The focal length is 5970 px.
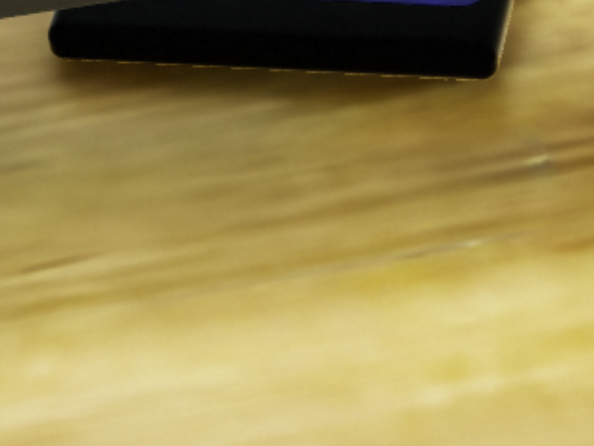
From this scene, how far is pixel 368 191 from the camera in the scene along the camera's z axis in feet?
3.335

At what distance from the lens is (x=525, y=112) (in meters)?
1.027

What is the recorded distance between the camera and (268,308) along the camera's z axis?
998mm

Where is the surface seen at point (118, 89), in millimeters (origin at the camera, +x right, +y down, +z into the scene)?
(-31, -23, 1042)

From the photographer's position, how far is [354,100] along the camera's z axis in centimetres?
103.4

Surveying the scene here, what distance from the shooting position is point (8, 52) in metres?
1.052

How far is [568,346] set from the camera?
98.4 cm

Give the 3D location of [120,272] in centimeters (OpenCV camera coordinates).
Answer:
(-3.0, 0.8, 100.8)

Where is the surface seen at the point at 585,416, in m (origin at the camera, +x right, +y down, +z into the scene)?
(0.047, 0.031, 0.972)

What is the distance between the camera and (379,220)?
101.1 centimetres

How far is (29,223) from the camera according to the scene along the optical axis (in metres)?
1.019

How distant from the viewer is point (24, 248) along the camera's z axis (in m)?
1.014
